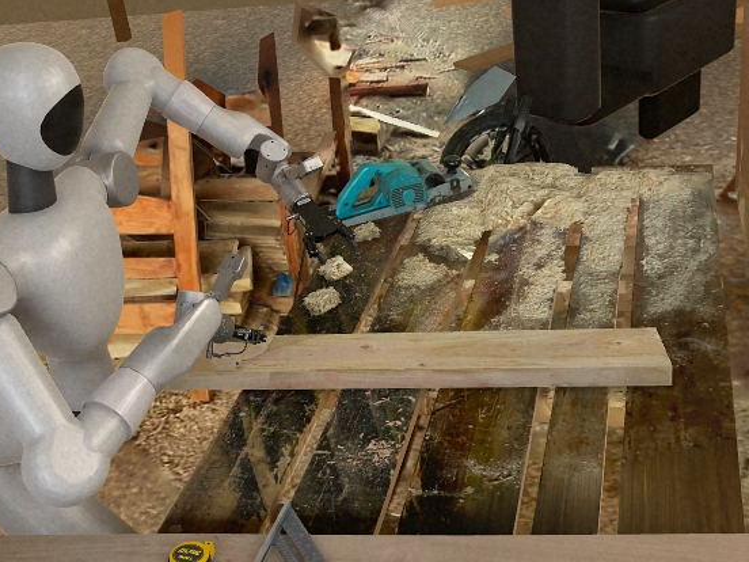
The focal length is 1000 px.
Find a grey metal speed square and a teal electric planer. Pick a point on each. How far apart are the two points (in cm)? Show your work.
Grey metal speed square: at (288, 521), depth ≈ 157.1 cm
Teal electric planer: at (405, 181), depth ≈ 254.3 cm
Gap across the image ≈ 65.0 cm
Depth gap = 254.3 - 157.1 = 97.2 cm
Straight-line distance = sqrt(gap across the image^2 + depth gap^2) = sqrt(65.0^2 + 97.2^2) = 116.9 cm
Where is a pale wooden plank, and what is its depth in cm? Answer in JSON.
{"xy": [392, 365], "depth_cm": 192.1}
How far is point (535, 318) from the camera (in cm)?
207.8
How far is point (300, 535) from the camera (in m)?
1.54
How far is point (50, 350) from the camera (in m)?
1.70
